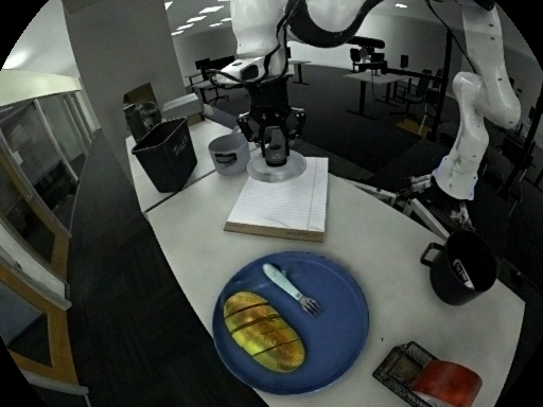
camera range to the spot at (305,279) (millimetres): 344
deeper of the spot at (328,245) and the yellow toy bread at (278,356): spot at (328,245)
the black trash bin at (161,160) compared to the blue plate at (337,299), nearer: blue plate
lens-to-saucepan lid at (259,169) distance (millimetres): 425
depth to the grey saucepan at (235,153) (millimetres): 544
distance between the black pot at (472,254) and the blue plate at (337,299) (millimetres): 294
